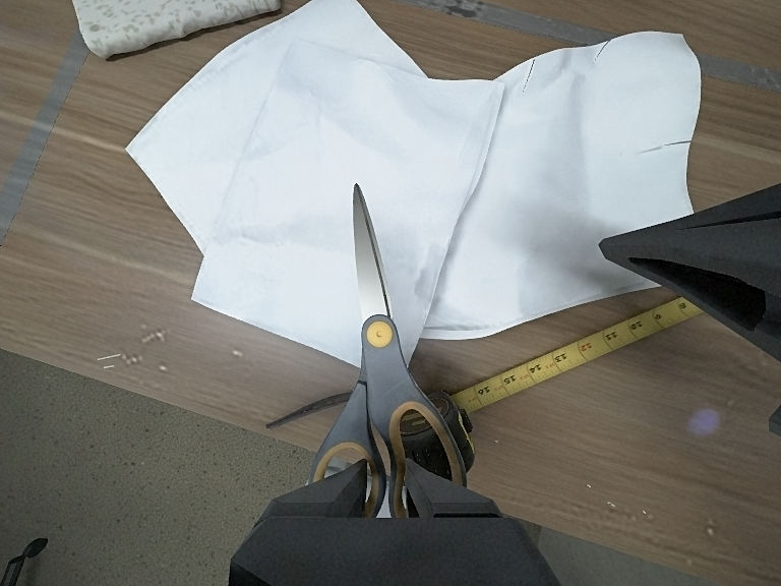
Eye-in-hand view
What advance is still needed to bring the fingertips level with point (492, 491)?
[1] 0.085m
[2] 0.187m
[1]
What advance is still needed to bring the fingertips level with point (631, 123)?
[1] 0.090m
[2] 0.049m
[2]
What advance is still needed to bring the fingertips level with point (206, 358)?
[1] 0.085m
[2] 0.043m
[1]
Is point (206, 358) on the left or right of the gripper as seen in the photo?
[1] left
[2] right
[1]
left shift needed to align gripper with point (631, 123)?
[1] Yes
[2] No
[2]
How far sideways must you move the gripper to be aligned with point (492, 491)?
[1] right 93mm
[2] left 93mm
[1]
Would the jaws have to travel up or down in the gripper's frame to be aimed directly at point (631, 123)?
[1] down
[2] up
[2]
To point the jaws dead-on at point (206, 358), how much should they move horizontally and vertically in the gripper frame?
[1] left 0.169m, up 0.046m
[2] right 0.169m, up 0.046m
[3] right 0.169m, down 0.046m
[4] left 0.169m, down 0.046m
[1]
